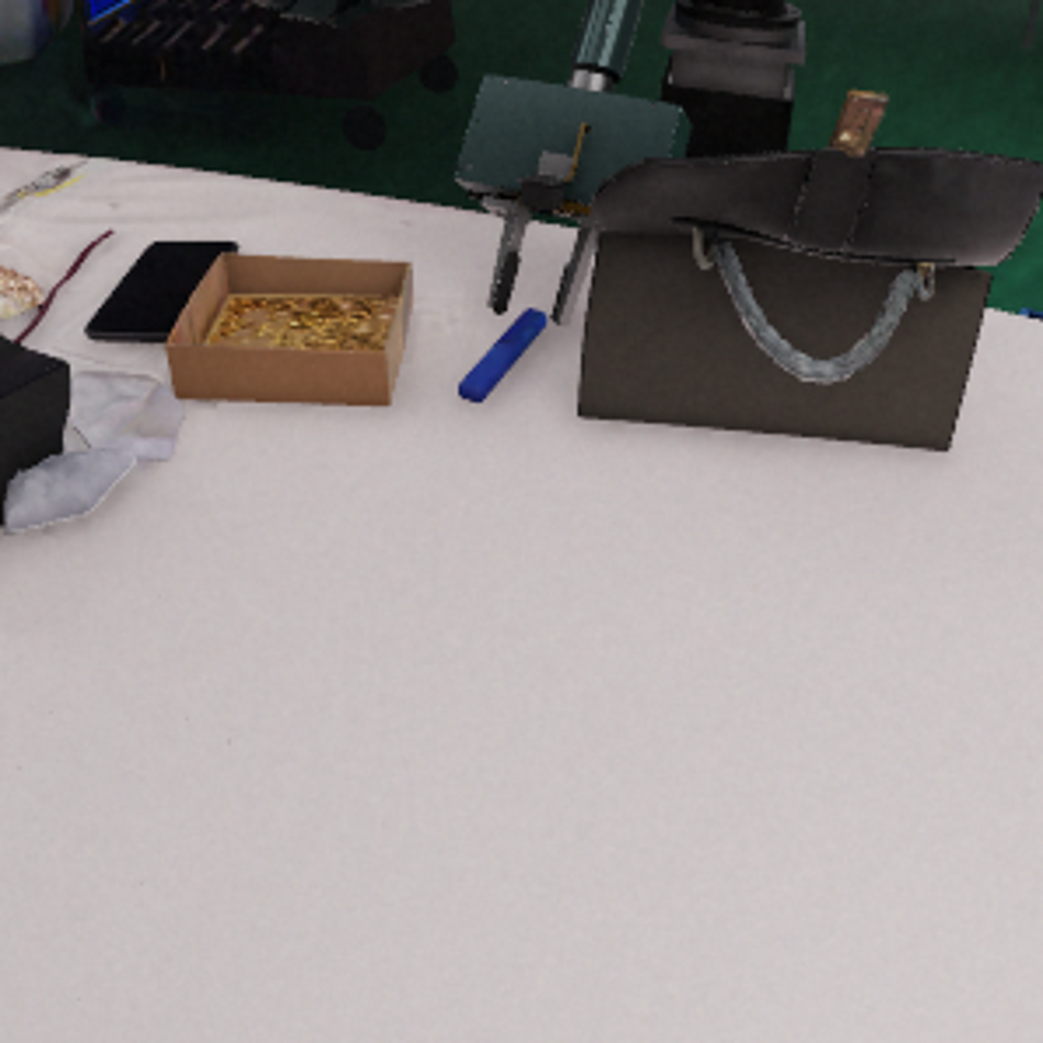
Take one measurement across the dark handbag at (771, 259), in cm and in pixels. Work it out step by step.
Physical span ≈ 23.7 cm
Edge pixels: (595, 243), (993, 279)
Span in pixels = √((993 − 595)² + (279 − 243)²) = 400 px
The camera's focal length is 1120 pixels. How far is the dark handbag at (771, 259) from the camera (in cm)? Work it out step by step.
Depth = focal length × physical span / span in pixels = 1120 × 23.7 / 400 = 66.4 cm
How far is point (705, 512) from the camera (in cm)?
65.2
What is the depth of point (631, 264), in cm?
64.8
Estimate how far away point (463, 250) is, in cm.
90.3
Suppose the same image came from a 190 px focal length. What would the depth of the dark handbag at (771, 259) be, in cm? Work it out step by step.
Depth = focal length × physical span / span in pixels = 190 × 23.7 / 400 = 11.3 cm
